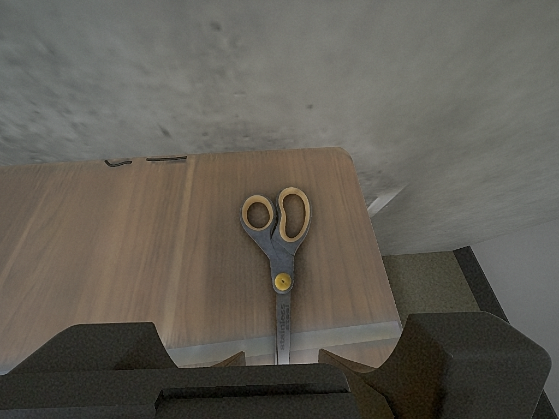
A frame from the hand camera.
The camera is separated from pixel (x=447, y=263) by 1.074 m.
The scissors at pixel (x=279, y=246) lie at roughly 0.203 m from the camera.
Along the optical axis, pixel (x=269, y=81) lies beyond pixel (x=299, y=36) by 0.030 m.
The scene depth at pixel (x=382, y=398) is 0.055 m.
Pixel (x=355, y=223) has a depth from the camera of 0.231 m.
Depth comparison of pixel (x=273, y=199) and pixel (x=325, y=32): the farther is pixel (x=273, y=199).
